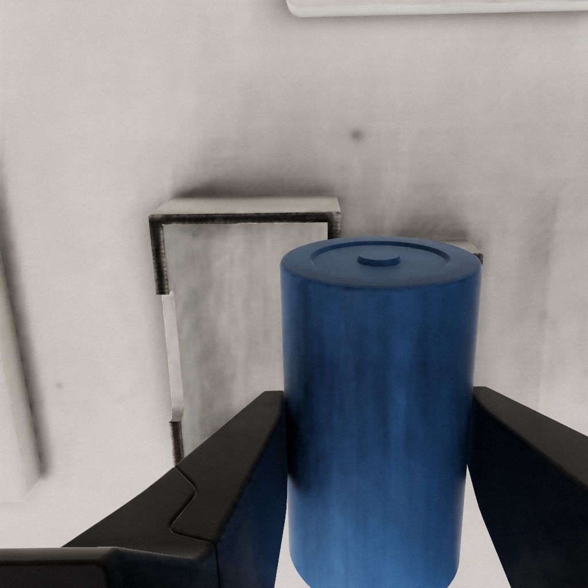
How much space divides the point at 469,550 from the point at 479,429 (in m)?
0.095

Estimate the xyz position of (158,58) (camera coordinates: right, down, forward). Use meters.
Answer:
(-0.030, -0.052, 0.131)

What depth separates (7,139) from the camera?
0.450 ft

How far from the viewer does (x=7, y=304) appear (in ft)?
0.489

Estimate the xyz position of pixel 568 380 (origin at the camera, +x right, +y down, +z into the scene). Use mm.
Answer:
(71, 22, 154)

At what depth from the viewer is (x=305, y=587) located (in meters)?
0.178

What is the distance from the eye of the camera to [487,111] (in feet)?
0.435

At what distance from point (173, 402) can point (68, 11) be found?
0.296 ft

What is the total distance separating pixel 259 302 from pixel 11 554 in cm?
11.3

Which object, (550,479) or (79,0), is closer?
(550,479)

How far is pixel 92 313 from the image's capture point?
151 mm

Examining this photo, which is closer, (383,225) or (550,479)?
(550,479)

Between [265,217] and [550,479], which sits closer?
[550,479]

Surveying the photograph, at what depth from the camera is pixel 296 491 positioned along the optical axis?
4.01 inches

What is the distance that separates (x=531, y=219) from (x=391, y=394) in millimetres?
76

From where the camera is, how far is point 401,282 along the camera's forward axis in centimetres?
8.3

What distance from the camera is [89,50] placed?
0.428 feet
